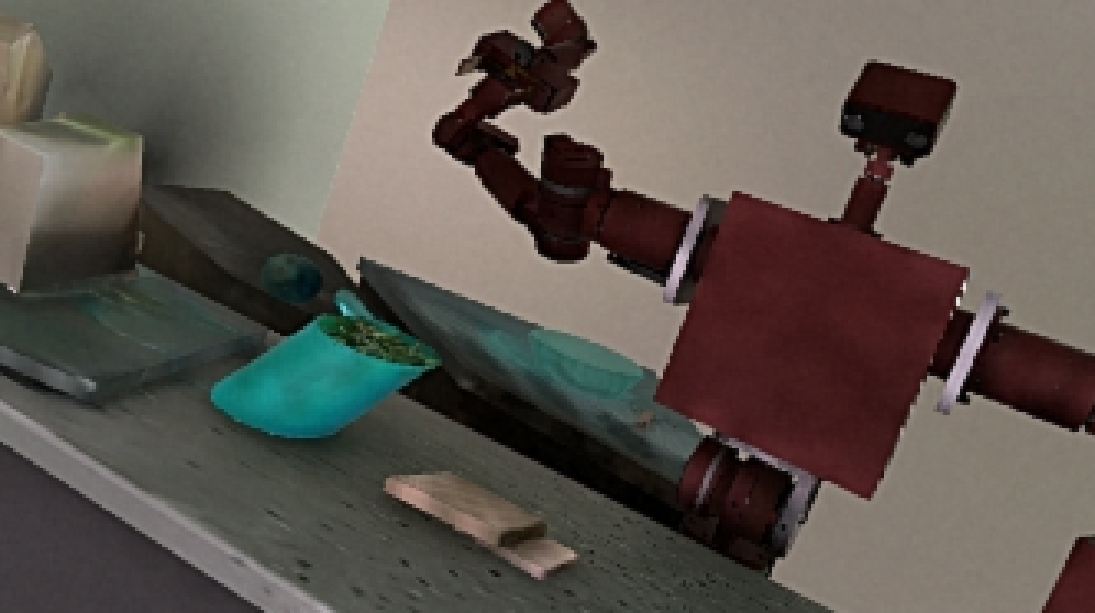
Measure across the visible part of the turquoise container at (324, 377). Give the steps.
True span: about 10.6 cm
Edge pixels: (296, 333), (352, 419)
Span in the image = sqrt((352 - 296)^2 + (419 - 333)^2) = 103 px
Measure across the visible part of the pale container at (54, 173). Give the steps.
True span: about 20.3 cm
Edge pixels: (49, 293), (58, 118)
Span in the image = sqrt((58 - 49)^2 + (293 - 118)^2) = 175 px
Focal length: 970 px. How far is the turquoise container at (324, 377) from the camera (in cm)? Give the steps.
Distance from the camera = focal length * true span / span in the image = 970 * 10.6 / 103 = 99.8 cm
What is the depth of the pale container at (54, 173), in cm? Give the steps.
Distance from the camera = focal length * true span / span in the image = 970 * 20.3 / 175 = 112.5 cm
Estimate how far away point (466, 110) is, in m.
1.663
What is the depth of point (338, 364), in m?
0.955
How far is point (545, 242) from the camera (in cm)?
145.5
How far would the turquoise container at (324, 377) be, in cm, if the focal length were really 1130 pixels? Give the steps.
Distance from the camera = focal length * true span / span in the image = 1130 * 10.6 / 103 = 116.3 cm
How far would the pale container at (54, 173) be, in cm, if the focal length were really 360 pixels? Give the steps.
Distance from the camera = focal length * true span / span in the image = 360 * 20.3 / 175 = 41.8 cm
